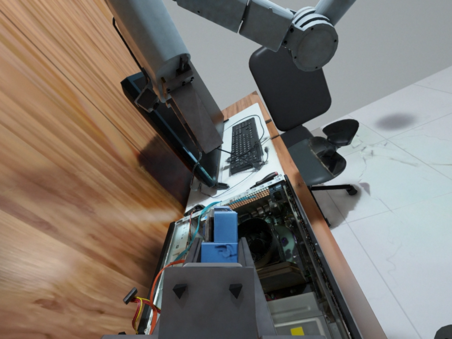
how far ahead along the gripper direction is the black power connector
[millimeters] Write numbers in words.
one hundred twenty-six millimetres
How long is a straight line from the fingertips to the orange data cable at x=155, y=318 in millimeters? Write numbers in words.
two hundred seventy-four millimetres
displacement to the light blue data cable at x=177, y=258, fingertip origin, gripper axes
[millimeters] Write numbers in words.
one hundred nine millimetres to the left; one hundred sixty millimetres down; two hundred forty-four millimetres forward
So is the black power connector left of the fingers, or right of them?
left
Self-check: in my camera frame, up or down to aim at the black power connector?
down
